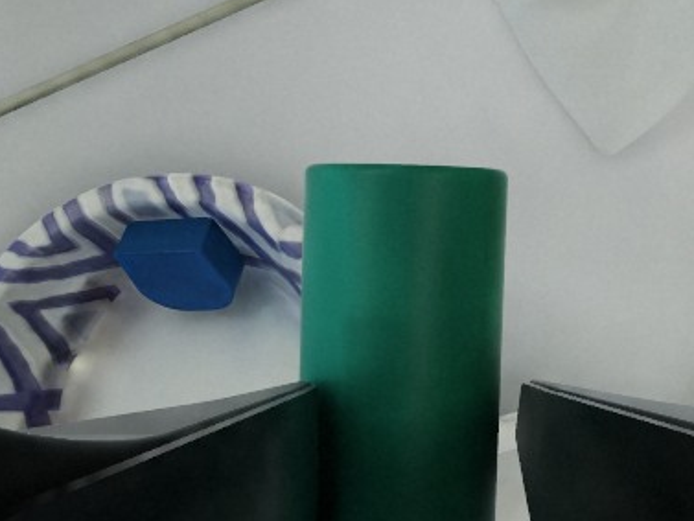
(1) Compute the depth of the blue block at (179, 258) in camera coordinates. I need it in m.
Solution: 0.209
(2) Does the blue block at (179, 258) surpass 0.016 meters in width? Answer yes or no.
Solution: Yes
(3) Work out how far the blue block at (179, 258) is from the green cylinder at (402, 394). I need it in m.
Solution: 0.142
(4) Depth reading at the green cylinder (m)?
Solution: 0.085
